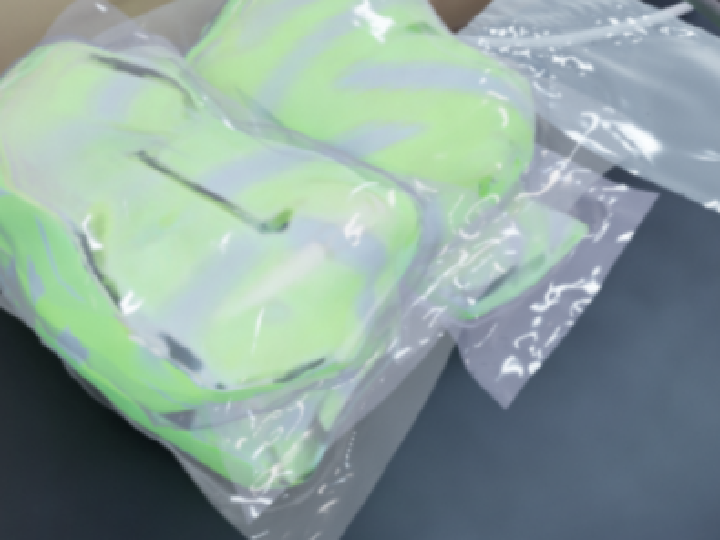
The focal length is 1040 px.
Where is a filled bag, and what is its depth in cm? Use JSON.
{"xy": [223, 290], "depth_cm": 27.5}
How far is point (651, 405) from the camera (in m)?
0.376
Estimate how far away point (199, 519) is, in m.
0.330
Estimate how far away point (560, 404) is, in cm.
37.3
